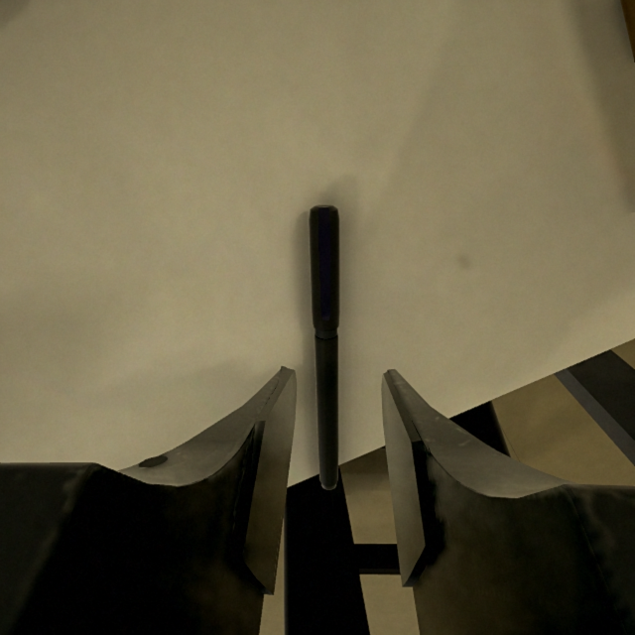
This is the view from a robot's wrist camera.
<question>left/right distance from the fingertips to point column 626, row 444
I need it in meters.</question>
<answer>Right 0.235 m.</answer>
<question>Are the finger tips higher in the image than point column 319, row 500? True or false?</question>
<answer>True.</answer>
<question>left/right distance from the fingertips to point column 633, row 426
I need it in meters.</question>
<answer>Right 0.232 m.</answer>
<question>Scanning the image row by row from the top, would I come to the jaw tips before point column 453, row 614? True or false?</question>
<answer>True.</answer>
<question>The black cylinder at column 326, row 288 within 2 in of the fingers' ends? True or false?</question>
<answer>True.</answer>
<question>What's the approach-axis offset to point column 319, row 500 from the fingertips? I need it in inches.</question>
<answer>2.7 in.</answer>
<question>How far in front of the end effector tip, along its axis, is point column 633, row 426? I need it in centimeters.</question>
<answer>6.5 cm.</answer>
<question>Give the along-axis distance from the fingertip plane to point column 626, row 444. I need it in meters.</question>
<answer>0.059 m.</answer>
